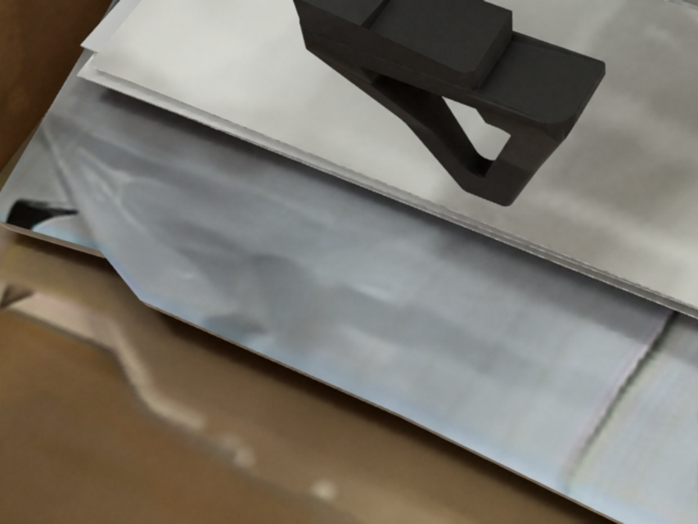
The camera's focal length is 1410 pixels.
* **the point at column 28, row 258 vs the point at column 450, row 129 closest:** point at column 450, row 129
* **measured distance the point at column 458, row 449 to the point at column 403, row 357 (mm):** 31
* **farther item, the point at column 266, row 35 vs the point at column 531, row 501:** point at column 266, row 35
